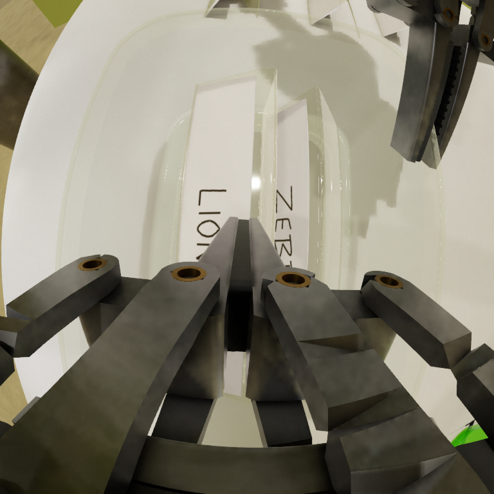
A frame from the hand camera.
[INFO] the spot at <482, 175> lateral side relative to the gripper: right
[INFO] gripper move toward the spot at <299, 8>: right by 6.6 cm; up by 24.7 cm; forward by 16.2 cm
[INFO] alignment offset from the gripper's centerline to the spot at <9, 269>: left by 25.9 cm; down by 4.6 cm
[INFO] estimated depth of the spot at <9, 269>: 17.4 cm
